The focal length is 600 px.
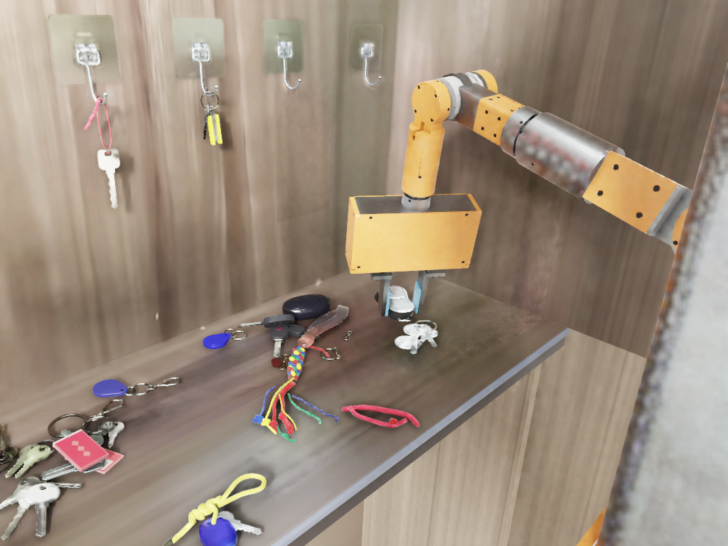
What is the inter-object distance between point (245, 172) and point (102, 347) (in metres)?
0.283

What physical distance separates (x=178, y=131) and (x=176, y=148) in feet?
0.066

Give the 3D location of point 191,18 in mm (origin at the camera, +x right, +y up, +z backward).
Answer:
(-194, 287, -676)

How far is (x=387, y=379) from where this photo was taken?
0.727 m

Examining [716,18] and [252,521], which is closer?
[252,521]

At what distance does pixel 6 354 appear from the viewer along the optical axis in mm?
642

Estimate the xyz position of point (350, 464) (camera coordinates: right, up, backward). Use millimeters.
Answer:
(-13, -188, -591)

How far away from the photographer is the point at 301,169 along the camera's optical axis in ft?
2.855

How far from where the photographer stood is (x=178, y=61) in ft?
2.233

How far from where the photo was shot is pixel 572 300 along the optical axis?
0.850m

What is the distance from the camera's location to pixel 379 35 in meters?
0.901

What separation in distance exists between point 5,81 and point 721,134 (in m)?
0.593

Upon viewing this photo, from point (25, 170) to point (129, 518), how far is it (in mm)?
352

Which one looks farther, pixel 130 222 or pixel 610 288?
pixel 610 288

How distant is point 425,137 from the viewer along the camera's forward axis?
66.1 centimetres

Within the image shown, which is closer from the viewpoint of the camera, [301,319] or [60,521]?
[60,521]

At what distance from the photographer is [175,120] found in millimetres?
701

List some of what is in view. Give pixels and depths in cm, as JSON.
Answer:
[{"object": "keys", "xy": [212, 528], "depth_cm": 50.2}, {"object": "keychain", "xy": [111, 387], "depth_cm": 67.9}, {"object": "wall hook", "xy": [96, 43], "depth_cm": 61.1}, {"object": "silver key", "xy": [110, 429], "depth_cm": 61.5}]
